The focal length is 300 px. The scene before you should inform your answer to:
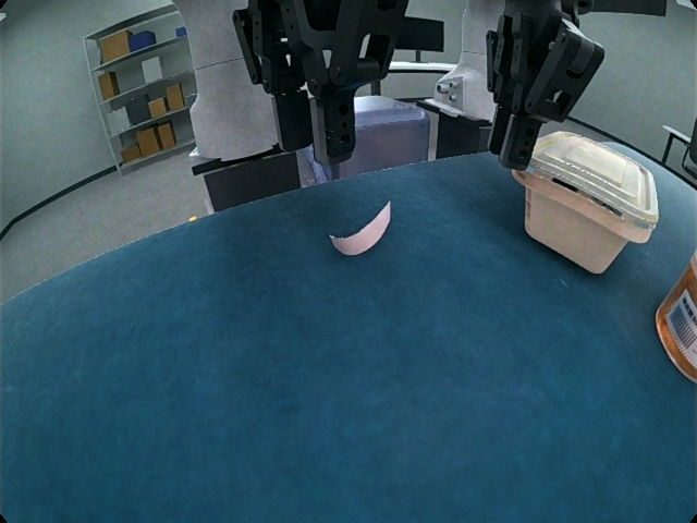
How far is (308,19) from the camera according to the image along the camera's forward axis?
3.98 inches

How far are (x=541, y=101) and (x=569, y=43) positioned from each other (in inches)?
1.61

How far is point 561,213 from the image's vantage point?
182 mm

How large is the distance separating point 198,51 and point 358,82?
1.128ft

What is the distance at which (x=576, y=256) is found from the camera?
0.190 m

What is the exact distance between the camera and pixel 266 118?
0.381 meters

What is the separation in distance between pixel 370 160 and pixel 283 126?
362mm

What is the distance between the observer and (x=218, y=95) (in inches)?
13.06

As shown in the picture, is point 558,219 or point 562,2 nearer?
point 562,2

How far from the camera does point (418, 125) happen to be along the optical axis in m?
0.496

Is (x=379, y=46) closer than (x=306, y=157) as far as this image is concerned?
Yes

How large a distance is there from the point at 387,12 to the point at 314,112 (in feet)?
0.198

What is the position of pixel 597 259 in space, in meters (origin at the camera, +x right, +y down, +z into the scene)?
(0.193, -0.001, 0.173)

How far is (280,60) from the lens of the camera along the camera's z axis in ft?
0.521

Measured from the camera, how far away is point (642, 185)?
169 mm

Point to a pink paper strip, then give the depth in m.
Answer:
(370, 232), 0.220 m

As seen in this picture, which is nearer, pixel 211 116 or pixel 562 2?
pixel 562 2

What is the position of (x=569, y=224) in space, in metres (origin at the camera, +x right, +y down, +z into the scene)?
(0.168, -0.028, 0.182)
